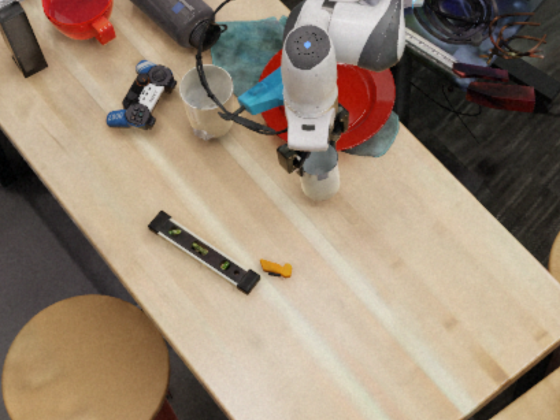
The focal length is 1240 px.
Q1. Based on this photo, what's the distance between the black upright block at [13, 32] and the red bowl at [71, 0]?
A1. Roughly 0.6 feet

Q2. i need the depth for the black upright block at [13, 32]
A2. Roughly 7.5 feet

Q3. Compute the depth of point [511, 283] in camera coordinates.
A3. Roughly 7.1 feet

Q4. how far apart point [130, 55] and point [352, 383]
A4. Roughly 2.6 feet

